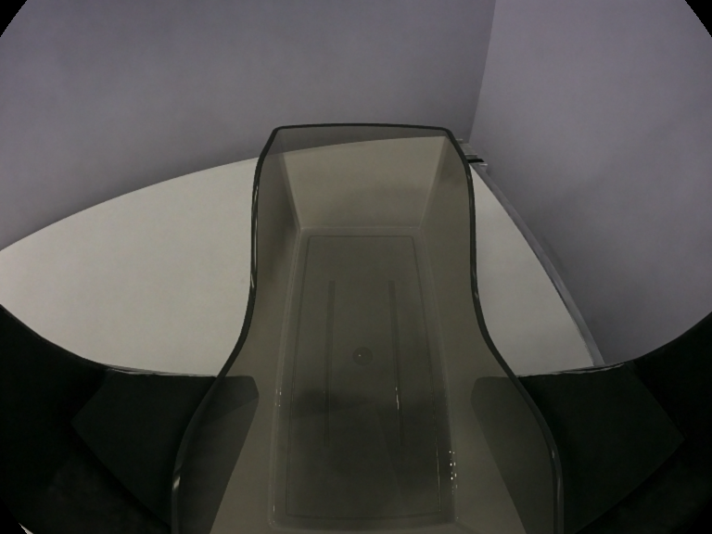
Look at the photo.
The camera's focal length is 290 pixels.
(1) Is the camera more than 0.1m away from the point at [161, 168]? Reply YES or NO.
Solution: YES
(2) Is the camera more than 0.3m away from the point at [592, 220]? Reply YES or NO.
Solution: NO
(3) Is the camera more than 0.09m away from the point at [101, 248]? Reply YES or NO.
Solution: YES
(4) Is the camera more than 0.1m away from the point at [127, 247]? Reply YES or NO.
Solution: YES
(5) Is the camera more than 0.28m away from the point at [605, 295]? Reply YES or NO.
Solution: NO
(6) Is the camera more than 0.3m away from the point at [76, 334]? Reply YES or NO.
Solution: NO
